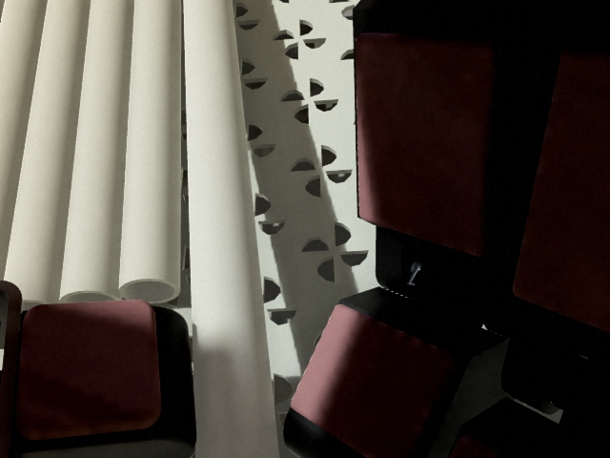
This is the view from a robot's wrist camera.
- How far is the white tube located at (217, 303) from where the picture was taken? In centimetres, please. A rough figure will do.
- 11 centimetres.
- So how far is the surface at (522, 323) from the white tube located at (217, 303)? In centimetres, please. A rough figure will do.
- 5 centimetres.
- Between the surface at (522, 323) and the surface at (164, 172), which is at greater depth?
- The surface at (164, 172).
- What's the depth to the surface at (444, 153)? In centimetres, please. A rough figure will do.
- 9 centimetres.
